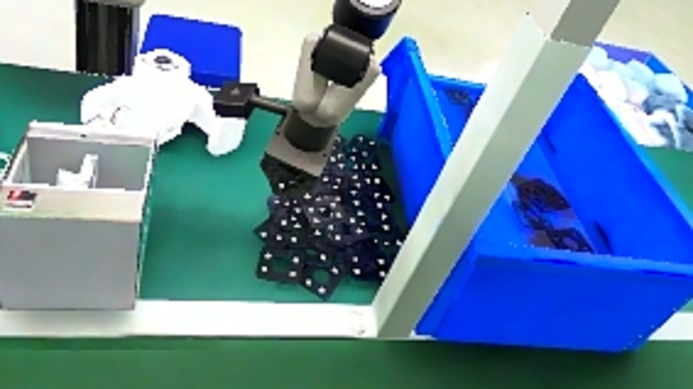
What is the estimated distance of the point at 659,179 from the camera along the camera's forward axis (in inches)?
28.78

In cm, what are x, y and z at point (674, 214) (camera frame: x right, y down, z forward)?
(41.6, 1.6, 69.9)

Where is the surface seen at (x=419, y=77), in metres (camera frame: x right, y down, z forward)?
(0.104, -0.175, 0.749)

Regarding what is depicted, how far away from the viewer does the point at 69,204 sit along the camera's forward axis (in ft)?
1.654

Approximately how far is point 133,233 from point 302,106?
0.660ft

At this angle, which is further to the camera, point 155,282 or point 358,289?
point 358,289

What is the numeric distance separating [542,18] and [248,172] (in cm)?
51.3

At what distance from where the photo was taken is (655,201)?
72.8cm

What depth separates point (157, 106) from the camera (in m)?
0.716

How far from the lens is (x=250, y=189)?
77.8cm

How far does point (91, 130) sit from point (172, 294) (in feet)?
0.675

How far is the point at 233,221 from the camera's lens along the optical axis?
733 millimetres

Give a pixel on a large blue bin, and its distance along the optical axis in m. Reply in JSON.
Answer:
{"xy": [635, 238], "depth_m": 0.754}

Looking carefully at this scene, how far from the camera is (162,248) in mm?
677

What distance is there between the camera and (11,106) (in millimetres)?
757

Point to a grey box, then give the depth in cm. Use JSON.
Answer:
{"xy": [57, 250], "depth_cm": 52.2}

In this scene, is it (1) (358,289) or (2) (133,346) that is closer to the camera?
(2) (133,346)

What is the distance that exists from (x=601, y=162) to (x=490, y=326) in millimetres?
330
